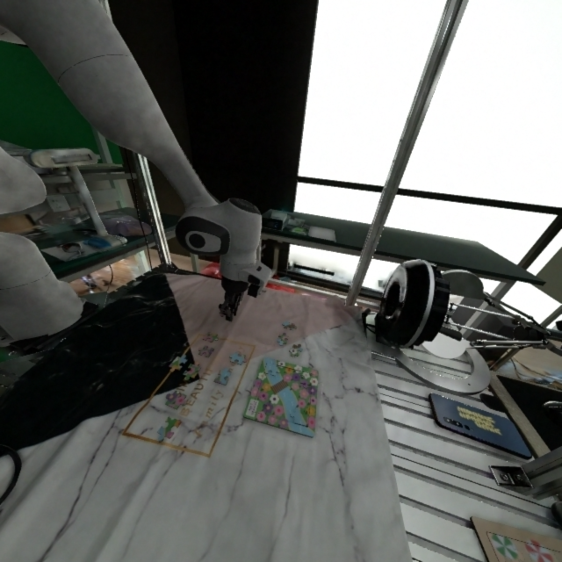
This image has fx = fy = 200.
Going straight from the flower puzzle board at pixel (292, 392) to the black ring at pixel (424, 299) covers 37.2 centimeters.
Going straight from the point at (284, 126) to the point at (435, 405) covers 191.3 centimeters.
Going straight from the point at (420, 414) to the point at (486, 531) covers 17.1 centimeters.
